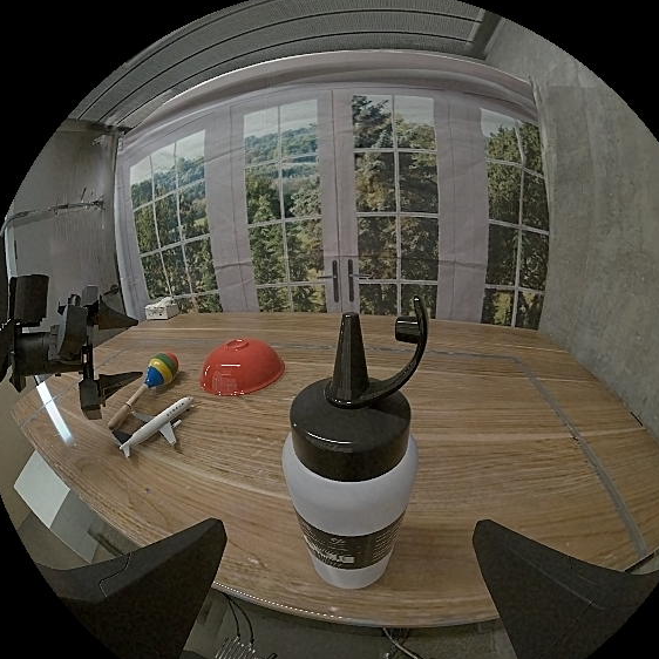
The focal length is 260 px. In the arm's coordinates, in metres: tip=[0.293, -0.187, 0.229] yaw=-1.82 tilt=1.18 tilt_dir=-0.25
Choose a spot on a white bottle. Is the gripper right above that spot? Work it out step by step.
White bottle: pixel (340, 548)
Where the gripper would land: (349, 607)
Error right in the image ≈ -0.005 m
Error up in the image ≈ 0.015 m
Image right, in the arm's axes = (cos(yaw), sin(yaw)) = (cos(-1.82), sin(-1.82)) = (-0.247, -0.969)
Image up, in the arm's axes = (-sin(yaw), cos(yaw)) = (0.969, -0.247)
Move = error right × image right + error up × image up = -0.005 × (-0.247, -0.969) + 0.015 × (0.969, -0.247) = (0.016, 0.001) m
New position = tip + move = (0.293, -0.187) + (0.016, 0.001) = (0.309, -0.186) m
Distance to move = √(0.016² + 0.001²) = 0.016 m
Lined up (within 0.02 m)? 0.016 < 0.02, so yes
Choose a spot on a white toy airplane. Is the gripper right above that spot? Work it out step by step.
White toy airplane: pixel (163, 422)
Where the gripper would land: (349, 607)
Error right in the image ≈ -0.262 m
Error up in the image ≈ 0.184 m
Image right, in the arm's axes = (cos(yaw), sin(yaw)) = (cos(-1.82), sin(-1.82)) = (-0.247, -0.969)
Image up, in the arm's axes = (-sin(yaw), cos(yaw)) = (0.969, -0.247)
Move = error right × image right + error up × image up = -0.262 × (-0.247, -0.969) + 0.184 × (0.969, -0.247) = (0.243, 0.208) m
New position = tip + move = (0.293, -0.187) + (0.243, 0.208) = (0.536, 0.021) m
Distance to move = √(0.243² + 0.208²) = 0.320 m
Lined up (within 0.02 m)? 0.320 ≥ 0.02, so no
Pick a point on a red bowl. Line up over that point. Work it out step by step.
Red bowl: pixel (245, 359)
Where the gripper would land: (349, 607)
Error right in the image ≈ -0.172 m
Error up in the image ≈ 0.320 m
Image right, in the arm's axes = (cos(yaw), sin(yaw)) = (cos(-1.82), sin(-1.82)) = (-0.247, -0.969)
Image up, in the arm's axes = (-sin(yaw), cos(yaw)) = (0.969, -0.247)
Move = error right × image right + error up × image up = -0.172 × (-0.247, -0.969) + 0.320 × (0.969, -0.247) = (0.353, 0.088) m
New position = tip + move = (0.293, -0.187) + (0.353, 0.088) = (0.646, -0.099) m
Distance to move = √(0.353² + 0.088²) = 0.364 m
Already lined up (within 0.02 m)? 0.364 ≥ 0.02, so no
